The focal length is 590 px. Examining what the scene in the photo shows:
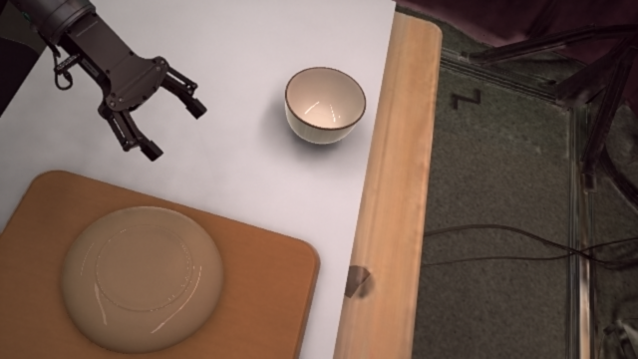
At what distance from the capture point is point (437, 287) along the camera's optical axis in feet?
5.02

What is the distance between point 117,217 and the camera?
2.286 ft

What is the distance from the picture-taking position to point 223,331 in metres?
0.67

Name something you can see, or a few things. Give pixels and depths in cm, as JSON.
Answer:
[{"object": "bowl", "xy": [321, 108], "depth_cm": 89.3}, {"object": "beige plate", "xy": [171, 281], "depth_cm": 66.6}]

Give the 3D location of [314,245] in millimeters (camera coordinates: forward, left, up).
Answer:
(775, 6, -86)

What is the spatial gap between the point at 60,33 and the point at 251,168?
316 mm

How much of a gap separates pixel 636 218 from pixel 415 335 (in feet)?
2.80

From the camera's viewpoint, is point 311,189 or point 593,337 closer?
point 311,189

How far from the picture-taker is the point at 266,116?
0.87 m

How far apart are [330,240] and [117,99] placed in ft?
1.09

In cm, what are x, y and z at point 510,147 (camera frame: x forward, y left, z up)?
(184.9, -59.7, 10.1)

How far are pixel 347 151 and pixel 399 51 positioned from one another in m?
0.27

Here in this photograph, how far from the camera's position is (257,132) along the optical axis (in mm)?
854

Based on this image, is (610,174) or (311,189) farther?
(610,174)

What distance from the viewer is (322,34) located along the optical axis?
0.99 metres

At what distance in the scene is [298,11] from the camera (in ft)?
3.31

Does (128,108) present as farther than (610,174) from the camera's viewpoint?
No

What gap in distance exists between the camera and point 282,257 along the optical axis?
738 millimetres
